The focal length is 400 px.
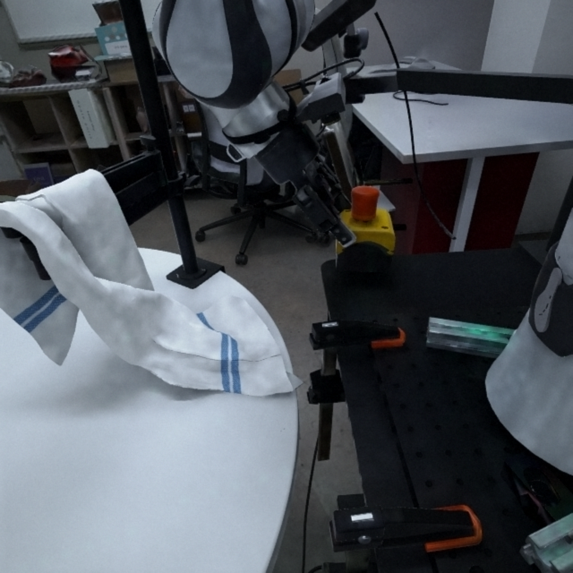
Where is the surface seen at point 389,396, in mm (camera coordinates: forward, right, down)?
(393, 103, 109)

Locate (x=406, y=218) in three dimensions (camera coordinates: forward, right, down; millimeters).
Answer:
(1509, 459, -258)

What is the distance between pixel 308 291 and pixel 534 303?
157.5cm

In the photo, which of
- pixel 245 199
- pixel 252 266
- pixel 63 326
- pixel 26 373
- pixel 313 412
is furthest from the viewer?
pixel 252 266

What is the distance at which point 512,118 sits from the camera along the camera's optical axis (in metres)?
1.43

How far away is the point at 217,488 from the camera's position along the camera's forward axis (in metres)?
0.42

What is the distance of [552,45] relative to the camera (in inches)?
64.79

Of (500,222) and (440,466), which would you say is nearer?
(440,466)

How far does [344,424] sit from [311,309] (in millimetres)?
601

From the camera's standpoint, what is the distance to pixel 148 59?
540 millimetres

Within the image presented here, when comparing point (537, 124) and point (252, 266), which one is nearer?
point (537, 124)

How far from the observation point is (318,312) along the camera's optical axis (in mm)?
1740

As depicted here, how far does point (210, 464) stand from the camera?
17.41 inches

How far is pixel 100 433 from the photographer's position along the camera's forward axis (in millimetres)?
482

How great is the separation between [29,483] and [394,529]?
0.40 metres

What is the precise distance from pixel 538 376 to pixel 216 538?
322 millimetres

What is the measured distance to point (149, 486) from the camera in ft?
1.40

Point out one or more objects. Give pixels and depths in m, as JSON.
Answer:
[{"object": "white towel", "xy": [92, 240], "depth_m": 0.490}, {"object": "desk chair", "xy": [252, 194], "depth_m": 2.099}, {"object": "black stand", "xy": [136, 44], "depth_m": 0.526}, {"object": "yellow emergency stop box", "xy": [377, 229], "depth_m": 0.525}]
